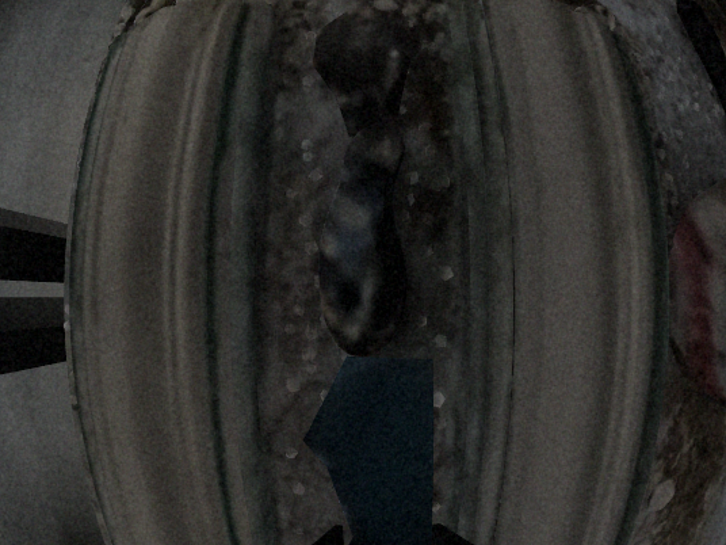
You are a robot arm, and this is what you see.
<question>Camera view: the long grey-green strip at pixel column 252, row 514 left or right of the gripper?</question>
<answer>left</answer>
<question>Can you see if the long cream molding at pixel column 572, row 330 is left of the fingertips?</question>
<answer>no</answer>
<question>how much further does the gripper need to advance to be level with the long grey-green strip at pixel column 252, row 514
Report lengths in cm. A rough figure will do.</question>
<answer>4 centimetres</answer>
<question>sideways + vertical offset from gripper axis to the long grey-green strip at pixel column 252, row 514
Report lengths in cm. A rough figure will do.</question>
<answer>left: 6 centimetres; down: 2 centimetres</answer>
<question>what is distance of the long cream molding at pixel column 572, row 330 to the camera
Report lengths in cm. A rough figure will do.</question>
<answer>15 centimetres</answer>
